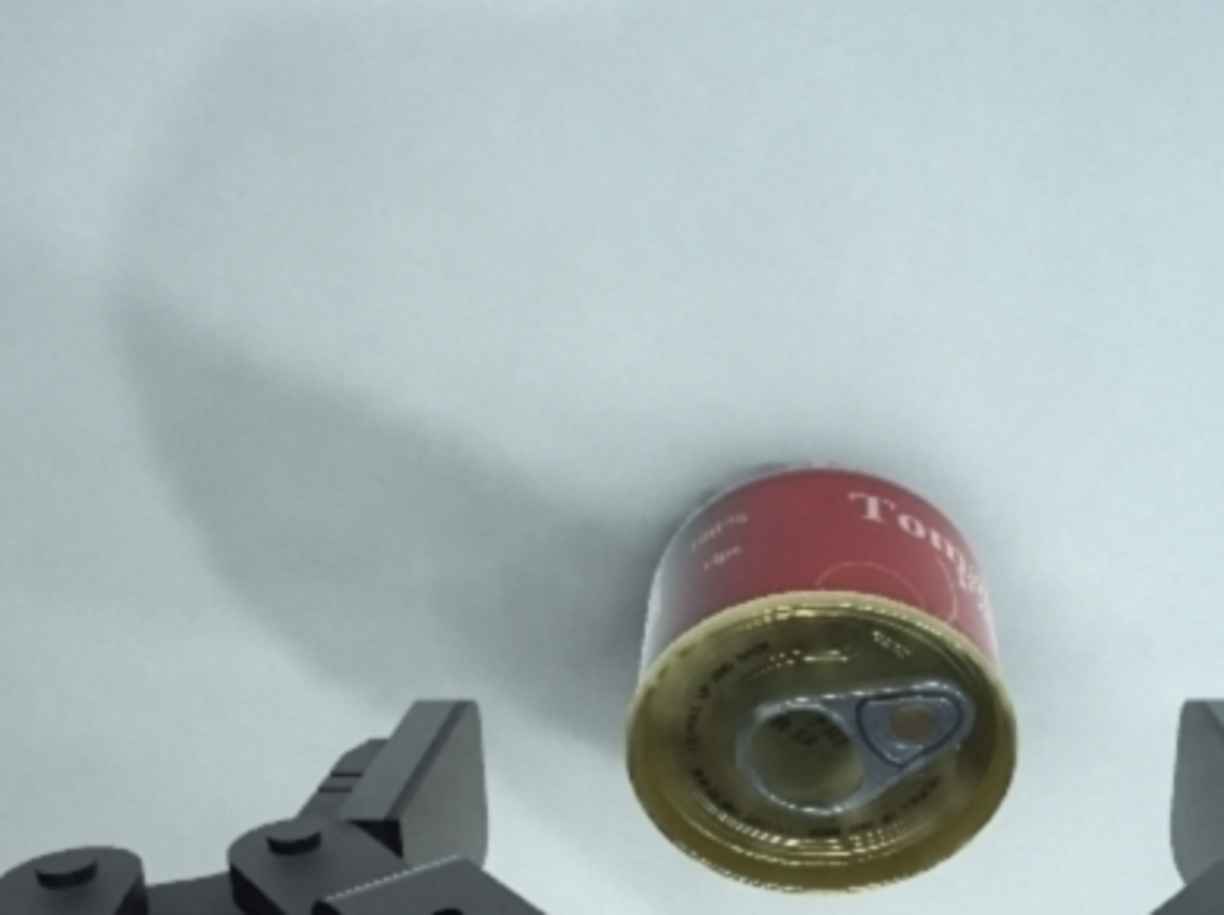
How much is the width of the can located at (791, 674)?
About 5.0 centimeters.
From the camera, how far is the can located at (791, 674)?
About 19.5 centimeters.
